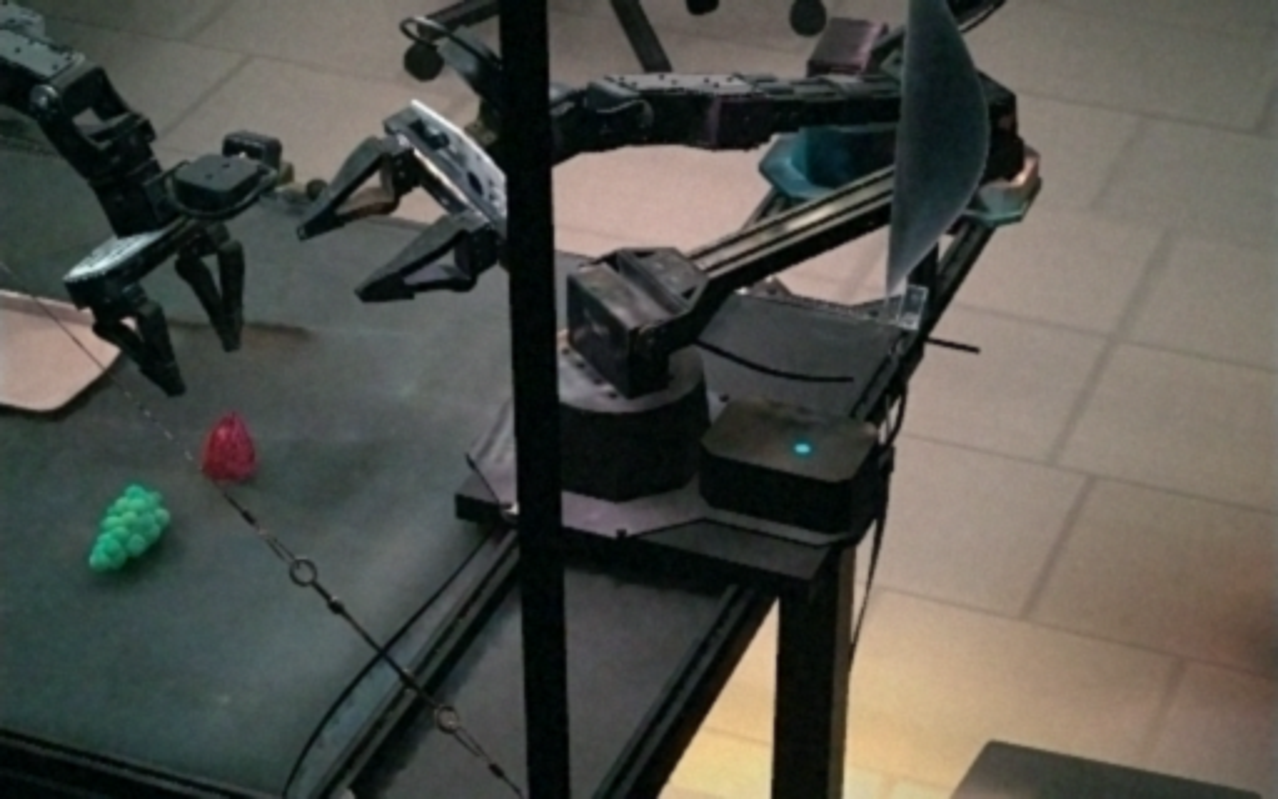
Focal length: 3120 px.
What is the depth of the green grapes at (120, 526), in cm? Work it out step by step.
Real size ≈ 3.7 cm
Edge pixels: (107, 513), (144, 550)
Size in pixels = sqrt((144 - 107)^2 + (550 - 513)^2) = 52 px
Distance = focal length * real size / size in pixels = 3120 * 3.7 / 52 = 222.0 cm
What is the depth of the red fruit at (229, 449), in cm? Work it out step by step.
Real size ≈ 5.2 cm
Edge pixels: (229, 412), (229, 481)
Size in pixels = 481 - 412 = 69 px
Distance = focal length * real size / size in pixels = 3120 * 5.2 / 69 = 235.1 cm
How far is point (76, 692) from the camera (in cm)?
209.0
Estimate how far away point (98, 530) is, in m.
2.251
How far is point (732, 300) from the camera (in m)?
2.536
